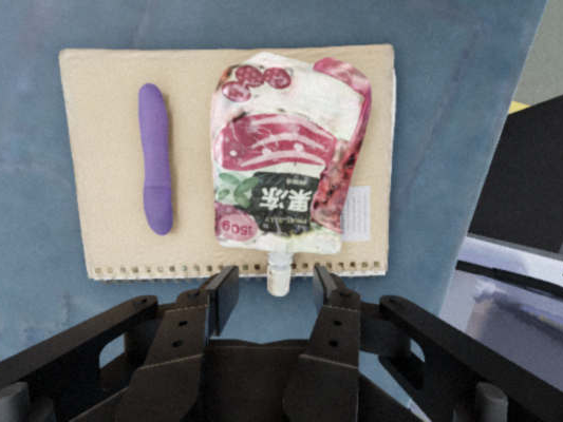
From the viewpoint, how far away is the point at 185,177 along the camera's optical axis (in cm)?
15.1

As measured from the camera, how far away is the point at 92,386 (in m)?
0.066

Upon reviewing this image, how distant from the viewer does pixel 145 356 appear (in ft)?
0.275

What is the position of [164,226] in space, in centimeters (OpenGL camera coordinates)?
(-7.4, -1.0, -14.4)

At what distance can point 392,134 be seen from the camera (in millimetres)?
148

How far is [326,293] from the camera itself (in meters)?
0.098

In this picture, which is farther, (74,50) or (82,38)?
(82,38)

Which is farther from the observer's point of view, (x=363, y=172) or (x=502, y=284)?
(x=502, y=284)

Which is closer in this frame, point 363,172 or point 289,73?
point 289,73

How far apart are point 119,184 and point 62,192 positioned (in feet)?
0.211

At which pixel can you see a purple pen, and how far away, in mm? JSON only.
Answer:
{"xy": [149, 92], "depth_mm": 134}

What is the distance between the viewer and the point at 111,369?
0.079 m

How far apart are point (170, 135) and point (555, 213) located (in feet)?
0.980

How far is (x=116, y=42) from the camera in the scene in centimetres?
16.4

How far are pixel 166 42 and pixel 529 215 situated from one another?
0.329 metres

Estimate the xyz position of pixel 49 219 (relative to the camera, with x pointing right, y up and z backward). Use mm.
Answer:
(-180, -7, -179)

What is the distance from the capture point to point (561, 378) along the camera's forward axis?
20.8cm

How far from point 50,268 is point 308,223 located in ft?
0.684
